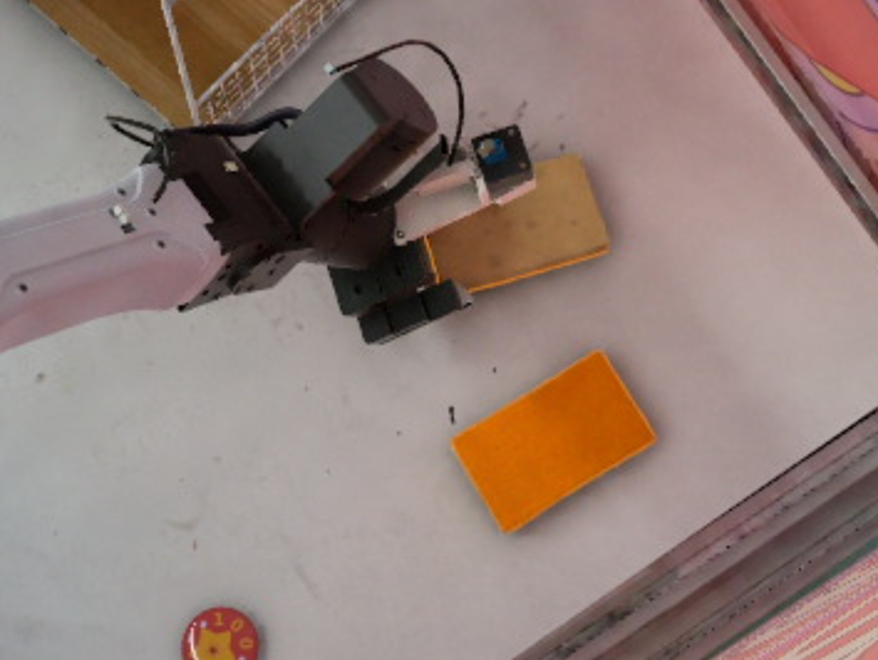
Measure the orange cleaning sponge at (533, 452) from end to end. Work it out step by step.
Physical span ≈ 11.4 cm
Endpoints: (476, 488), (629, 395)
Span in pixels = √((629 - 476)² + (488 - 395)²) = 179 px
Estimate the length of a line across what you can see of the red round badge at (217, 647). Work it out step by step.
Physical span ≈ 4.8 cm
Endpoints: (181, 647), (260, 647)
Span in pixels = 260 - 181 = 79 px
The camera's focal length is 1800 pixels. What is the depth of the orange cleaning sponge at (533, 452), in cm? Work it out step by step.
Distance from the camera = focal length × physical span / span in pixels = 1800 × 11.4 / 179 = 114.6 cm
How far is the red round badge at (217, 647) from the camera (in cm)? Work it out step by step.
Distance from the camera = focal length × physical span / span in pixels = 1800 × 4.8 / 79 = 109.4 cm
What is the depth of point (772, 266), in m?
1.20
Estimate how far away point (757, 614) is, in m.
1.18
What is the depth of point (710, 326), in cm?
118.2
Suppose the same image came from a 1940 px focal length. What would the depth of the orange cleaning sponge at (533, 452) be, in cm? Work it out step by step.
Distance from the camera = focal length × physical span / span in pixels = 1940 × 11.4 / 179 = 123.6 cm
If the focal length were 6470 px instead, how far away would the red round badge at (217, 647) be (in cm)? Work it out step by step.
Distance from the camera = focal length × physical span / span in pixels = 6470 × 4.8 / 79 = 393.1 cm
